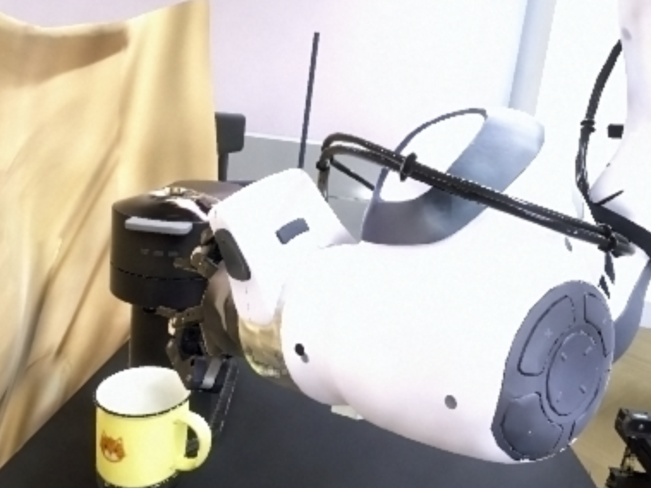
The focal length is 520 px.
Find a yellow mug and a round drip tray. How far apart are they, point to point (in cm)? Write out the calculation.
Yellow mug: at (124, 454), depth ≈ 49.6 cm
Round drip tray: at (105, 487), depth ≈ 51.9 cm
Gap in the image plane ≈ 5.1 cm
Depth gap = 51.9 − 49.6 = 2.3 cm
Distance = √(gap in the image plane² + depth gap²) = √(5.1² + 2.3²) = 5.6 cm
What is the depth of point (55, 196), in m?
0.856
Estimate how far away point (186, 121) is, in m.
1.084
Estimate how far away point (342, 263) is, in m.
0.267
